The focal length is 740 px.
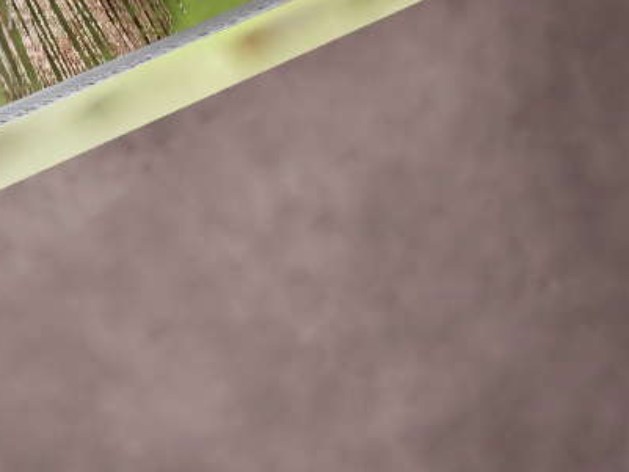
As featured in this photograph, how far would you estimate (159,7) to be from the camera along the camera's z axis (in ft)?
3.19

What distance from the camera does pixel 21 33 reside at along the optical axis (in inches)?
36.64

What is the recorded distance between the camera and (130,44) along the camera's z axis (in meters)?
0.97

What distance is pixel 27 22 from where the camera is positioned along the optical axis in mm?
926

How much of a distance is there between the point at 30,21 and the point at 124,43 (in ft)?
0.39

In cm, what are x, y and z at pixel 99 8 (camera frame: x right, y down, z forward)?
(-28.1, -29.9, 95.0)

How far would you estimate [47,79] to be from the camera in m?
0.95

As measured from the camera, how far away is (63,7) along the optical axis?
0.94 m

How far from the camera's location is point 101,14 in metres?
0.95

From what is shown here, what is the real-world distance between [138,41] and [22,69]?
6.02 inches

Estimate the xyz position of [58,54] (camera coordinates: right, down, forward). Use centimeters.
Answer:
(-33.3, -23.8, 94.7)

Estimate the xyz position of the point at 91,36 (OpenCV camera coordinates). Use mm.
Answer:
(-292, -262, 953)

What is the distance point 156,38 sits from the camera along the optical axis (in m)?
0.98

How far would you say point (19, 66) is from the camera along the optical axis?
0.94 meters
